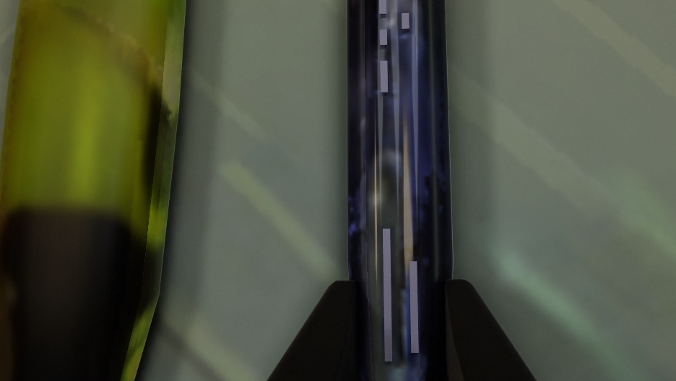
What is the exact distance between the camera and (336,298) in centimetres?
10.3

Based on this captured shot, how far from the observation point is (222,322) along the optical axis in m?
0.125

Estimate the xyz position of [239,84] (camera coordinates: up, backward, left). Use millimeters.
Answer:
(16, -128, 15)

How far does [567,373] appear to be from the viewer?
121mm

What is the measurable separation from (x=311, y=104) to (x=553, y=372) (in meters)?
0.052

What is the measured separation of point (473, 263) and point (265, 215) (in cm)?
3.1

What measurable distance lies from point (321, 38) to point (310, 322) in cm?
4.9

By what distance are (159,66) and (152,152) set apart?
12mm

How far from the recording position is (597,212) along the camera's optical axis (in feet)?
0.404

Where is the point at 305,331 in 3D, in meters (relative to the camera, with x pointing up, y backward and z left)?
(-0.016, -0.094, 0.004)

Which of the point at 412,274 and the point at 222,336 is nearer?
the point at 412,274

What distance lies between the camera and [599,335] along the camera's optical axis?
122mm

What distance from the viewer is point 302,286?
0.125m

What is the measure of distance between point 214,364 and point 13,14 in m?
0.062

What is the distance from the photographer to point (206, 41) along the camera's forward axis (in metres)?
0.129

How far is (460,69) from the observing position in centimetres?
12.6

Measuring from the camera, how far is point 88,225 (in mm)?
113

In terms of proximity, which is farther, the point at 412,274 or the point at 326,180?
the point at 326,180

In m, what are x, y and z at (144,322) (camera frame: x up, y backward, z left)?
(-0.018, -0.117, 0.027)
